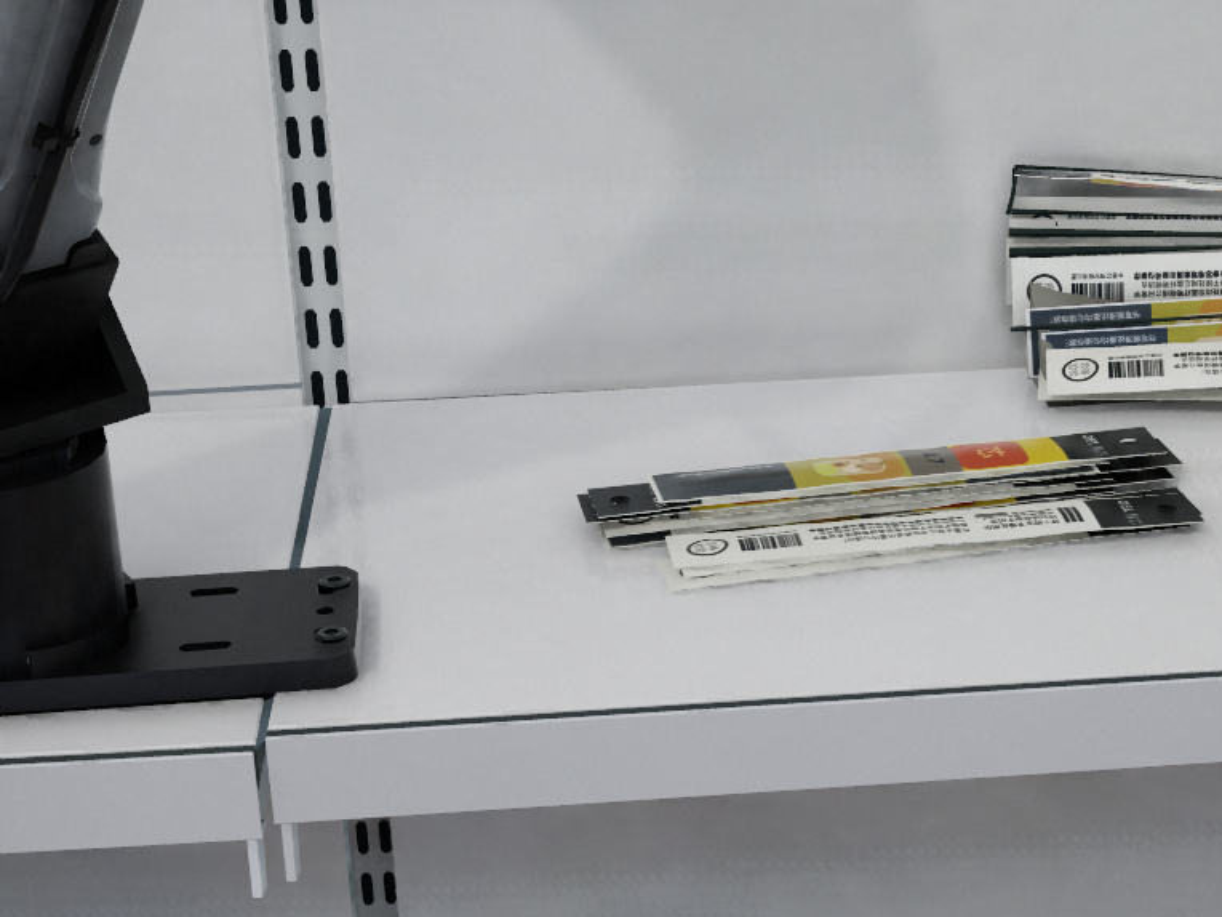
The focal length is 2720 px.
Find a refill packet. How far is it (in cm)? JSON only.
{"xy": [909, 557], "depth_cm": 88.9}
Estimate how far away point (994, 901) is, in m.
1.167
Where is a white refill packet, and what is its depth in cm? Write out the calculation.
Position in the image: (842, 538)
Opposite edges: (670, 552), (1192, 506)
Size in pixels = √((1192 − 670)² + (552 − 506)²) = 524 px
True size ≈ 17.6 cm
Distance from the camera = focal length × true size / size in pixels = 2720 × 17.6 / 524 = 91.4 cm
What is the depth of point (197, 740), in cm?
78.9
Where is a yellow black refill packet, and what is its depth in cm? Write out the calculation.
Position in the image: (843, 474)
Opposite edges: (653, 489), (1156, 439)
Size in pixels = √((1156 − 653)² + (489 − 439)²) = 505 px
True size ≈ 17.7 cm
Distance from the camera = focal length × true size / size in pixels = 2720 × 17.7 / 505 = 95.3 cm
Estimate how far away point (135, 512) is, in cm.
94.5
